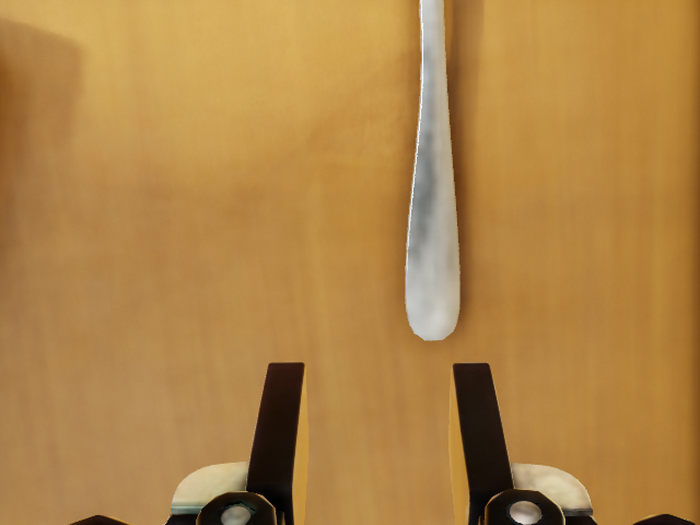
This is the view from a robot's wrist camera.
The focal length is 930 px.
The distance of the point at <435, 430> from the silver utensil at pixel <431, 241> is about 5.7cm.
In this image, the depth of the silver utensil at pixel <431, 241> is roughly 25.3cm.
The straight-line distance between the point at <553, 428> and the point at <260, 72> is 13.1cm.
The z-distance from the camera to the point at <435, 430> is 27.0cm.
When the point at <553, 428> and the point at <537, 486> are compared by camera distance, the farther is the point at <553, 428>.
The estimated distance from the point at <498, 253> to the point at <331, 470> is 8.1cm.
Relative to the camera, the point at <53, 383> sits at a depth of 27.0cm.
